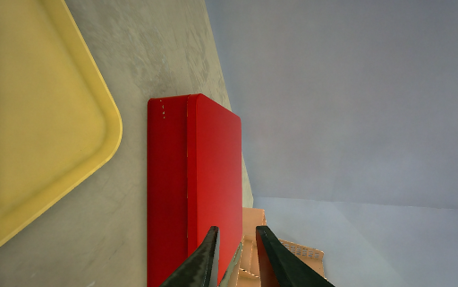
forward reach from fingertips to the surface at (x=165, y=149) (meters) = 0.087
offset from gripper axis to the red box at pixel (x=168, y=258) (meters; positive means left and up) = (0.074, -0.058)
jaw tips to the red box at pixel (x=168, y=258) forward along the gripper's axis (meters) = 0.086
the surface at (x=165, y=149) in-plane gripper correction (meters; use signs: + is left and up) = (0.080, 0.064)
